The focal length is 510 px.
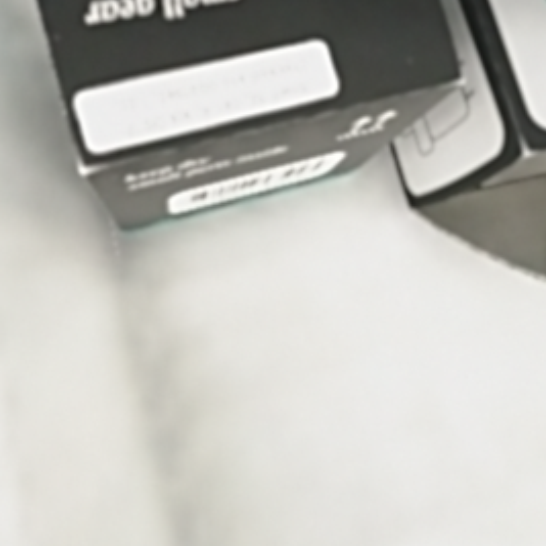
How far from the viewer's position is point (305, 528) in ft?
0.397

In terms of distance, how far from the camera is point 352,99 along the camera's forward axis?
0.071 meters

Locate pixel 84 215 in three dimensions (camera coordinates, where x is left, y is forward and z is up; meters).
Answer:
(0.040, 0.110, 0.014)

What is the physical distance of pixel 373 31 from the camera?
7.1 centimetres

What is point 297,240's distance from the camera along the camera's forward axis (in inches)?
4.90

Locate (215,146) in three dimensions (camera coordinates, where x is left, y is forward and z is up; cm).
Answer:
(0.8, 6.9, 1.9)

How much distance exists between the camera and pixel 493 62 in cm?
8.4

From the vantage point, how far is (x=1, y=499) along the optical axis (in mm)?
75

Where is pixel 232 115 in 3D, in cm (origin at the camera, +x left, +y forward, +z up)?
(0.5, 6.7, 2.3)

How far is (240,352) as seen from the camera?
0.121 m

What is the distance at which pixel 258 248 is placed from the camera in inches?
4.84

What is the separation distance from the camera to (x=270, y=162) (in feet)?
0.290
